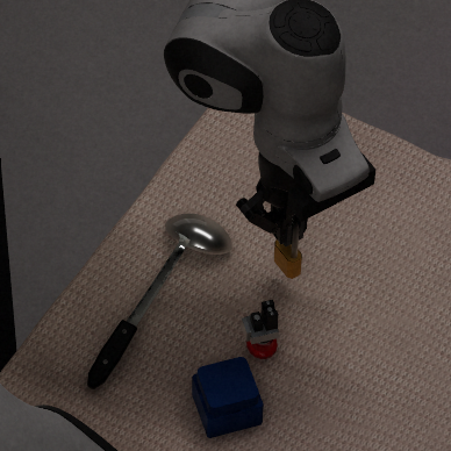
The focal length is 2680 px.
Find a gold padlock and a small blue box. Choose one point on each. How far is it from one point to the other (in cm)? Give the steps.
Gold padlock: at (293, 259), depth ≈ 288.3 cm
Small blue box: at (227, 409), depth ≈ 278.4 cm
Difference across the image ≈ 16.6 cm
Depth difference = 288.3 - 278.4 = 9.9 cm
Distance = √(difference across the image² + depth difference²) = √(16.6² + 9.9²) = 19.3 cm
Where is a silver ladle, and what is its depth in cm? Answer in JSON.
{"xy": [203, 237], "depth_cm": 293.5}
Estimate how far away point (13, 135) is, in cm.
400.2
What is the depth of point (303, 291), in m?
2.937
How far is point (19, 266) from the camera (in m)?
3.855
